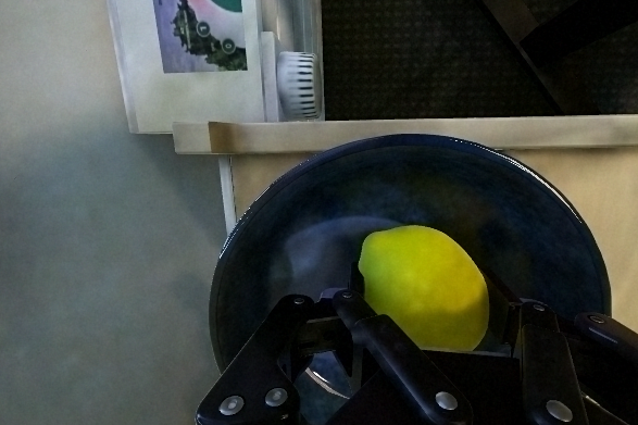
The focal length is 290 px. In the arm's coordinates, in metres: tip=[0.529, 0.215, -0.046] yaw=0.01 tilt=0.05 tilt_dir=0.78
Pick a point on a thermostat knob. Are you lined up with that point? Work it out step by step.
Thermostat knob: at (298, 65)
Spot straight below the gripper: (411, 263)
Error right in the picture ≈ -0.097 m
Error up in the picture ≈ 0.143 m
Picture right, in the arm's axes = (cos(yaw), sin(yaw)) = (cos(0.01), sin(0.01)) = (1.000, 0.010)
Picture up, in the arm's axes = (-sin(yaw), cos(yaw)) = (-0.010, 1.000)
Move = error right × picture right + error up × picture up = -0.097 × (1.000, 0.010) + 0.143 × (-0.010, 1.000) = (-0.098, 0.142) m
Goal = tip + move = (0.529, 0.215) + (-0.098, 0.142) = (0.431, 0.357) m
Length of the move = √((-0.098)² + 0.142²) = 0.173 m
Lined up (within 0.02 m)? 0.173 ≥ 0.02, so no
